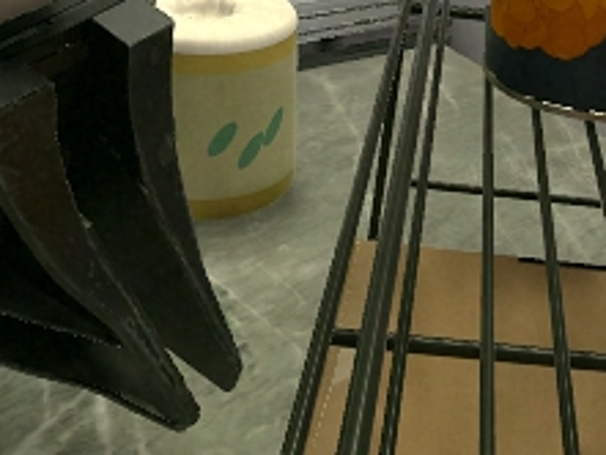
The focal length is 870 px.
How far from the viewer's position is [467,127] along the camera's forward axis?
568 mm

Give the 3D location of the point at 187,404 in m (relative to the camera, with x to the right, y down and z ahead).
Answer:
(-0.034, 0.054, 0.281)

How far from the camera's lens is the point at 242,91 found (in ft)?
1.420

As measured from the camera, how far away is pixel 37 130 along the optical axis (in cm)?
23.1

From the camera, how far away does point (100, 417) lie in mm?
358

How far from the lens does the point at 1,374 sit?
379 millimetres

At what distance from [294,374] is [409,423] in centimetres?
13.4

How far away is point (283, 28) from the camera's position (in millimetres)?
436

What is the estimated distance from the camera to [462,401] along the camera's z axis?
252mm

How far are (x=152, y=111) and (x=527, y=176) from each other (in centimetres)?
30.5

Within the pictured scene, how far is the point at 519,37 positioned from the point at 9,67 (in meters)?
0.145

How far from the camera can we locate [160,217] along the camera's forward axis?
0.911ft

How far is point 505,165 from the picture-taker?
1.725 feet

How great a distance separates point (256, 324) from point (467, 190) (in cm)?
11.4

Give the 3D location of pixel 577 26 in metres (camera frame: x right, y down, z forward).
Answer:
(0.082, -0.061, 0.251)

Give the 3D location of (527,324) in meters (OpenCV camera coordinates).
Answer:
(0.073, 0.032, 0.280)
